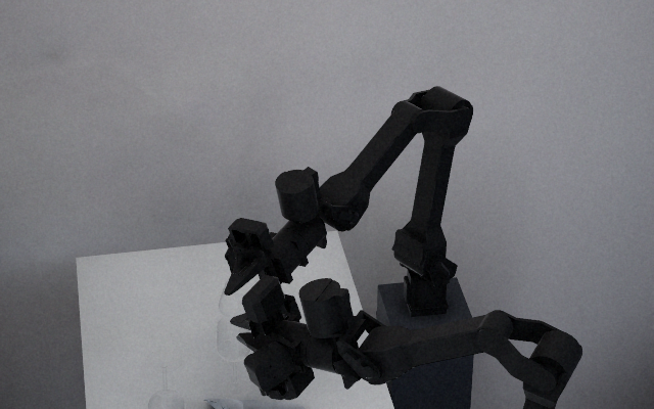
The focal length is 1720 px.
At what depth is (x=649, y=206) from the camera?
3.401m

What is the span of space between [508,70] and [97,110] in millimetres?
756

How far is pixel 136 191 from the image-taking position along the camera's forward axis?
10.462ft

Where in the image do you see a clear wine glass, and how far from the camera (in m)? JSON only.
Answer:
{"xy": [234, 347], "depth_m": 2.446}

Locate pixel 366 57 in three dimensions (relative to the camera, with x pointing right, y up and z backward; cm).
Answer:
(7.1, 26.5, -311.6)

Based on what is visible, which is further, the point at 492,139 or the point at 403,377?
the point at 492,139

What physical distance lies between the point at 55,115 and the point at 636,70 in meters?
1.078

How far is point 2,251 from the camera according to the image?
3210 millimetres

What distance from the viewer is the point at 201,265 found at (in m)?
3.019

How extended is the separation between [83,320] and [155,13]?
0.550 meters

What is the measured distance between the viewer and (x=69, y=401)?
3.425 m

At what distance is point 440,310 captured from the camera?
9.507 ft

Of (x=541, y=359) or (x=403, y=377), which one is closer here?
(x=541, y=359)

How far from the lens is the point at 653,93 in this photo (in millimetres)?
3260

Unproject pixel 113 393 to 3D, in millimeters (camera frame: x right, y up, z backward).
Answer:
(-338, -299, -2728)

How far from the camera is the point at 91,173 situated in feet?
10.340

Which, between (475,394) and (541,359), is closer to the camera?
(541,359)

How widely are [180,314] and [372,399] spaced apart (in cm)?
38.7
